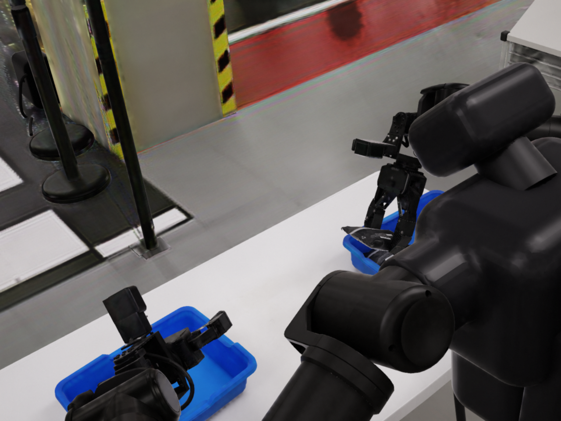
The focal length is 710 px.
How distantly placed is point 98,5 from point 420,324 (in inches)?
79.25

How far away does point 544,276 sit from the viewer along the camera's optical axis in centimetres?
67.8

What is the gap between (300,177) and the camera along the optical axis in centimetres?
336.4

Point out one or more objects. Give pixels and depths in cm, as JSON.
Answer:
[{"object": "black packet", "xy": [373, 235], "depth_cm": 135.4}]

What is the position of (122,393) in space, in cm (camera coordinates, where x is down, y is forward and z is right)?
(21.9, 84.6, -19.0)

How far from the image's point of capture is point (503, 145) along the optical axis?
0.761 metres

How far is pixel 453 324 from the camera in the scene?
67.9cm

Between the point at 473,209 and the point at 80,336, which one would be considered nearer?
the point at 473,209

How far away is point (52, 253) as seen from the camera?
118.32 inches

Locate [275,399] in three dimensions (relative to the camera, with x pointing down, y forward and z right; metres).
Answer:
(0.362, 1.351, -0.010)

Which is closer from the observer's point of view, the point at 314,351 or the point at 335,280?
the point at 314,351

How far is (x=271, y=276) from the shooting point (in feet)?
5.386

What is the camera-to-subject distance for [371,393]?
65.1 cm

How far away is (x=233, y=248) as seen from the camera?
1.736 m

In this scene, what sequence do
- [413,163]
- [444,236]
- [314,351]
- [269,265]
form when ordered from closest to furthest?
[314,351]
[444,236]
[413,163]
[269,265]

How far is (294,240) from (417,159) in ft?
1.563

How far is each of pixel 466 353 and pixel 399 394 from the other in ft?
1.917

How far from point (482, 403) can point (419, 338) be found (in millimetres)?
267
